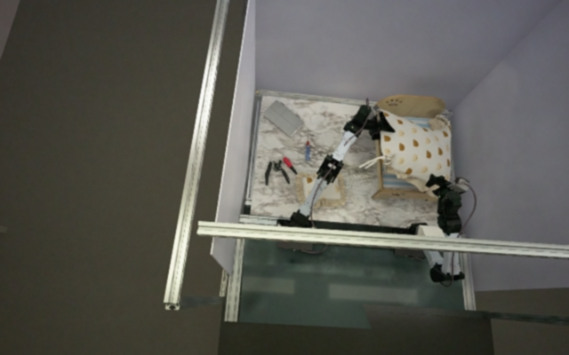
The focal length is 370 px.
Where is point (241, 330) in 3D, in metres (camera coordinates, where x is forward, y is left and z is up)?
(1.745, 0.204, -0.726)

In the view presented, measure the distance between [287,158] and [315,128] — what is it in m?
0.247

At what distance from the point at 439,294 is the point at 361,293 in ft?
1.324

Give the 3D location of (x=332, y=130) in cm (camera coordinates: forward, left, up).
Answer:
(210.2, -27.6, 26.6)

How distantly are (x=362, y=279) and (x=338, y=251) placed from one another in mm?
179

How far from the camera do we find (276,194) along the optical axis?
1.954 metres

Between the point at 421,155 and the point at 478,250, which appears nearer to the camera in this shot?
the point at 478,250

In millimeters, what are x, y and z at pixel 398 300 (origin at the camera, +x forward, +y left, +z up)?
(1837, -569, -614)

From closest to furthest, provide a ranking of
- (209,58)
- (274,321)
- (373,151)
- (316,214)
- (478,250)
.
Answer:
(478,250) < (209,58) < (274,321) < (316,214) < (373,151)

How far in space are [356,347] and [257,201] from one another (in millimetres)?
861

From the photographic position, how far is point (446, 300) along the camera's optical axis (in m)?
1.857

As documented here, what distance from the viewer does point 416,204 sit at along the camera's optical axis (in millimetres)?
2002

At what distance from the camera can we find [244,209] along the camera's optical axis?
1.932m

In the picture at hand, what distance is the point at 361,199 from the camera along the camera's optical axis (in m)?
1.986

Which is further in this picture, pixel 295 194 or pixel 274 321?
pixel 295 194

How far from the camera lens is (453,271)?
1.542 m

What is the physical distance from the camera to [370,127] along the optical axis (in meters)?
1.853

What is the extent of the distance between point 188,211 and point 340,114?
145.5 centimetres

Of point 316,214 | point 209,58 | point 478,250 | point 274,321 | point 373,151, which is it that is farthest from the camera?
point 373,151

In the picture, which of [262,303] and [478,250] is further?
[262,303]

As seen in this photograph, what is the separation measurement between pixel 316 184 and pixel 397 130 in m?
0.512

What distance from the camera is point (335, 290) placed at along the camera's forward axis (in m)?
1.826

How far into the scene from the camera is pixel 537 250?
0.874m
